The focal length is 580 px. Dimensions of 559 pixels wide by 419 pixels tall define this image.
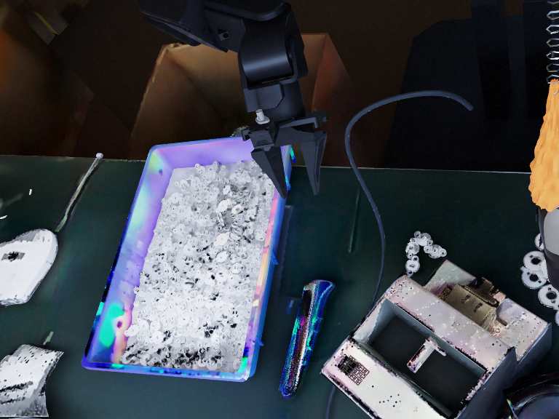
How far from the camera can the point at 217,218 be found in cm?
84.1

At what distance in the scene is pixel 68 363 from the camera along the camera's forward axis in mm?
870

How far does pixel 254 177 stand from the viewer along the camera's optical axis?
2.895ft

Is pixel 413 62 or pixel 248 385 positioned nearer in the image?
pixel 248 385

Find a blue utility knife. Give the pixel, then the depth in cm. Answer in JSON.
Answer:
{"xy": [310, 302], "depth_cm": 75.1}

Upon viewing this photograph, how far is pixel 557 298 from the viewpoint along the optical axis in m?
0.654

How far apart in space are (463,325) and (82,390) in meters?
0.565

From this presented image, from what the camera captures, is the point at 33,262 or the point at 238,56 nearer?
the point at 238,56

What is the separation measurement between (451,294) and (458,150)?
864 mm

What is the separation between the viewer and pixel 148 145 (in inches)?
52.38

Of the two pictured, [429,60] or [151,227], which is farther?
[429,60]

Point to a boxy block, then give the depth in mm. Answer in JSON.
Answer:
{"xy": [461, 365], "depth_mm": 571}

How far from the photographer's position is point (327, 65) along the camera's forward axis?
48.73 inches

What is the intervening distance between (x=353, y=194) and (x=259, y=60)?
0.245 metres

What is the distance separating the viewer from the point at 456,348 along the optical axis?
1.744ft

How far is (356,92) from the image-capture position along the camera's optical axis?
139.5 cm

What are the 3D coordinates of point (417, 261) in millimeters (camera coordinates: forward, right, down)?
(737, 175, 66)

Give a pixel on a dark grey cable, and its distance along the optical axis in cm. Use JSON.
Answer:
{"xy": [381, 273], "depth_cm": 70.0}

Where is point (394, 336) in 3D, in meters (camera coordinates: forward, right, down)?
(0.610, 0.122, 0.134)

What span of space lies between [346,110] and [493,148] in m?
0.361
